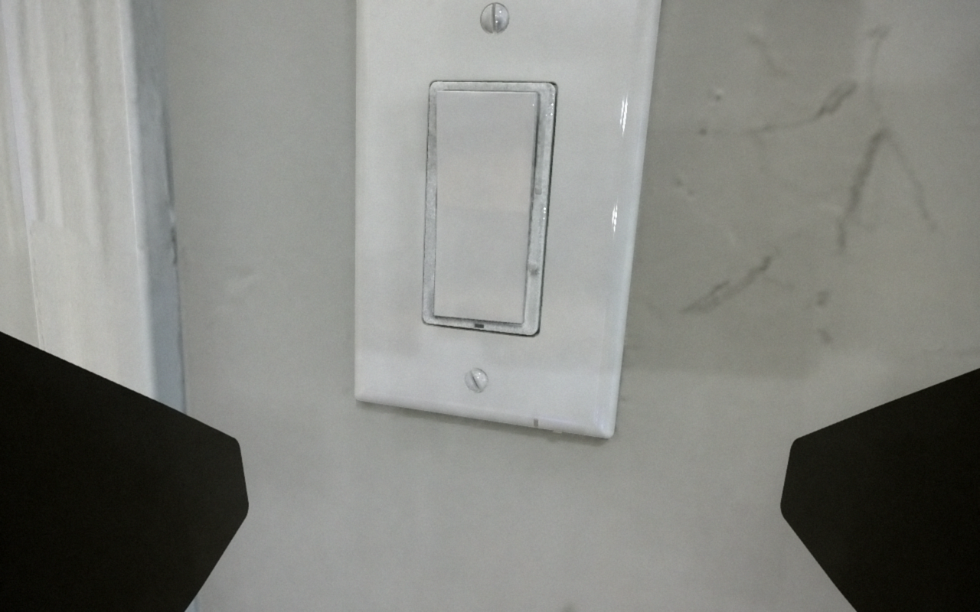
1. From the fingertips, how far forward (along the gripper axis) is the light switch rocker, in centimetres? A rough figure will do.
8cm.
2. Camera view: the spot at (825, 308) left or right of the gripper?
Right.
3. Find the gripper displacement, left-right and up-down in the camera view, that aligns it with the spot at (471, 476). (Unit: centimetres) A rough figure will do.
Left: 1cm / down: 6cm.
4. Is the gripper going to be short of the spot at (471, 476) even after moving 10cm in the direction it points?
No.
5. How would you describe where the spot at (850, 139) is, relative to the fingers, on all three gripper axes, in centimetres? A rough figure will do.
Right: 8cm / up: 4cm / forward: 7cm.
6. From the end effector's own viewpoint, up or down to point at the light switch rocker?
Up.
